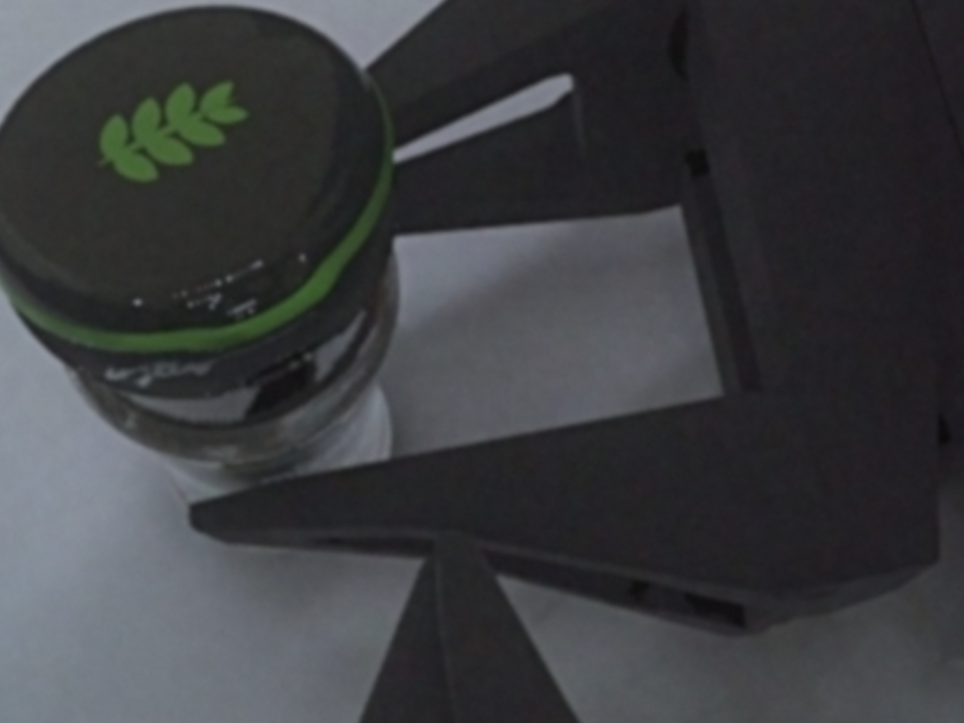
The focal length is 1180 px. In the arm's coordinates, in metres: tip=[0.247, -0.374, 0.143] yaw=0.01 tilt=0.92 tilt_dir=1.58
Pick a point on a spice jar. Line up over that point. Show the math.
Spice jar: pixel (254, 285)
Where the gripper would land: (421, 662)
Error right in the picture: about -0.017 m
Error up in the picture: about 0.022 m
Picture right, in the arm's axes = (cos(yaw), sin(yaw)) = (cos(0.01), sin(0.01)) = (1.000, 0.010)
Picture up, in the arm's axes = (-sin(yaw), cos(yaw)) = (-0.010, 1.000)
Move = error right * picture right + error up * picture up = -0.017 * (1.000, 0.010) + 0.022 * (-0.010, 1.000) = (-0.017, 0.022) m
Goal = tip + move = (0.247, -0.374) + (-0.017, 0.022) = (0.230, -0.352) m
Length of the move = sqrt((-0.017)^2 + 0.022^2) = 0.028 m
Lined up already (within 0.02 m)? 0.028 >= 0.02, so no
